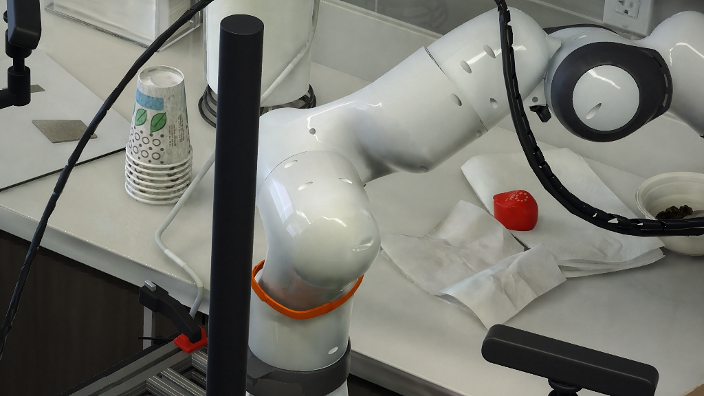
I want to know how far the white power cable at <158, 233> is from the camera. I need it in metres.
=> around 3.02 meters
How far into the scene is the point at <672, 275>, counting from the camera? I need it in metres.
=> around 3.07 meters
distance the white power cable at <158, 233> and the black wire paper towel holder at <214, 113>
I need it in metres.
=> around 0.34 meters
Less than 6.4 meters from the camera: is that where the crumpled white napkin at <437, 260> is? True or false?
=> true
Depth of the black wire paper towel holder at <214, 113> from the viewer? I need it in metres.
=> around 3.31 meters
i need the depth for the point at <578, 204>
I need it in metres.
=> around 2.41 meters
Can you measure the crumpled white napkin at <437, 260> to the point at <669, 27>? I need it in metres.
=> around 0.68 meters
